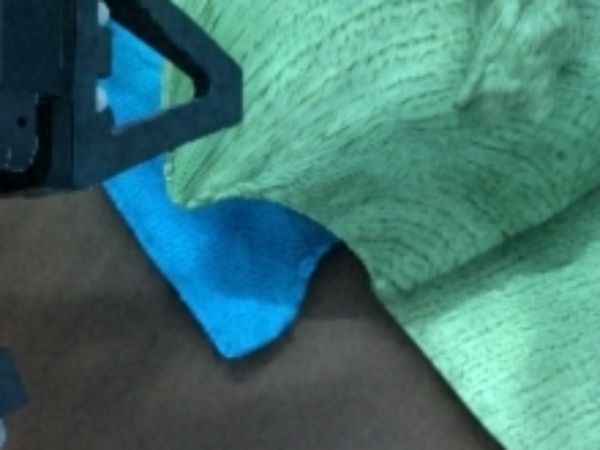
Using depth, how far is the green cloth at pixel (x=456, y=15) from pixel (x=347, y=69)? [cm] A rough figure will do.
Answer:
Between the green cloth at pixel (x=456, y=15) and pixel (x=347, y=69), the distance is 4 cm.
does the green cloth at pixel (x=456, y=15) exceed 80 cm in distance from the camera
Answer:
no
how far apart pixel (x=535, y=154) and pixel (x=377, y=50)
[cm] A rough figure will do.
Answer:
Pixel (x=535, y=154) and pixel (x=377, y=50) are 6 cm apart.
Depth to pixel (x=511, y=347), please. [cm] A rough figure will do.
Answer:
From the viewpoint of this photo, pixel (x=511, y=347) is 48 cm away.
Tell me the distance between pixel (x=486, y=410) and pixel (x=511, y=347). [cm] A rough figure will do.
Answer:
Pixel (x=486, y=410) and pixel (x=511, y=347) sit about 2 cm from each other.
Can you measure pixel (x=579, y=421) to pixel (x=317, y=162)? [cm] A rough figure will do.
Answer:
The distance from pixel (x=579, y=421) to pixel (x=317, y=162) is 12 cm.
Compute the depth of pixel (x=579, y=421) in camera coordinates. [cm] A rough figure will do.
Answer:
From the viewpoint of this photo, pixel (x=579, y=421) is 48 cm away.
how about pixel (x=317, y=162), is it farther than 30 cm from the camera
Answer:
yes
